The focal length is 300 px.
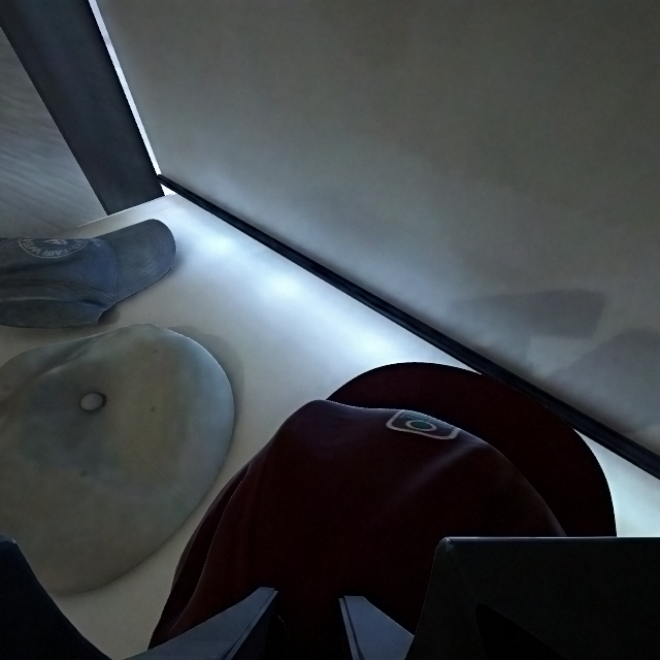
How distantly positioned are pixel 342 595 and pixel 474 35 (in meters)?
0.257

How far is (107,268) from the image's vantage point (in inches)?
14.98

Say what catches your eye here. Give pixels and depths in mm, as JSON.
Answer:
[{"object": "blue grey cap", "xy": [74, 268], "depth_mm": 355}]

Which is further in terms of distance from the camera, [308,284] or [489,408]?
[308,284]

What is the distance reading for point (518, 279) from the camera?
220 millimetres

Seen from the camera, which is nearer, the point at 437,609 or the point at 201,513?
the point at 437,609

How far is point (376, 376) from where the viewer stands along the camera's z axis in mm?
269

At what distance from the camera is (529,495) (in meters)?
0.119

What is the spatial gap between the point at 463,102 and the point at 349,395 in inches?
8.69

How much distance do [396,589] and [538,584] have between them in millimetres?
81

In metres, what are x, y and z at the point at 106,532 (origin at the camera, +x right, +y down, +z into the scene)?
(-0.150, 0.136, 0.199)

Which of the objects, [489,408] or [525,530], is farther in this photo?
[489,408]

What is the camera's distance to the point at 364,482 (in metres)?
0.113

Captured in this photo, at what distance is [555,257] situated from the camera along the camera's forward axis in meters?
0.196

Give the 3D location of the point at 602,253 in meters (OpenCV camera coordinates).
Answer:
(0.164, -0.046, 0.178)

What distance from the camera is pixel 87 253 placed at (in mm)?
375

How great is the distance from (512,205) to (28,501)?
0.376 m

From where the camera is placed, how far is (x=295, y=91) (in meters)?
0.259
